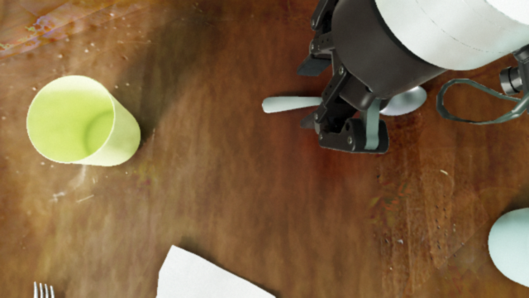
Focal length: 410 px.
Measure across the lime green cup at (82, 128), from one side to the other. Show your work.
Real size ≈ 7.7 cm
Edges: (80, 163), (87, 77)
Size in the image = sqrt((87 - 80)^2 + (163 - 77)^2) = 86 px
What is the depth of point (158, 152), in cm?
42.0
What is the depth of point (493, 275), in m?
0.373
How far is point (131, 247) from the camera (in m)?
0.406
